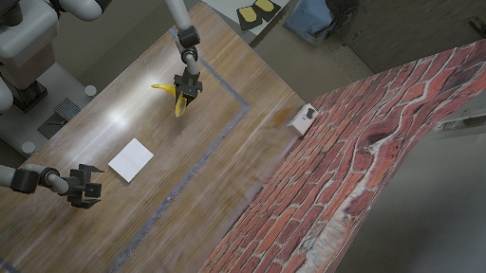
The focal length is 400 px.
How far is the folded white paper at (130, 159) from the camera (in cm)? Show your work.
True size ≈ 14.5 cm
Opposite edges: (117, 173), (144, 146)
Size in pixels = √((144 − 117)² + (173 − 146)²) = 38 px
Depth = focal length × true size / size in pixels = 400 × 14.5 / 38 = 152.6 cm
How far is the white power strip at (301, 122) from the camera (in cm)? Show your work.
True size ≈ 14.7 cm
Opposite edges: (293, 132), (313, 108)
Size in pixels = √((313 − 293)² + (132 − 108)²) = 31 px
Depth = focal length × true size / size in pixels = 400 × 14.7 / 31 = 189.7 cm
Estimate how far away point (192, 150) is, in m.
1.60
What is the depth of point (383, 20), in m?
2.69
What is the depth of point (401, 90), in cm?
136.6
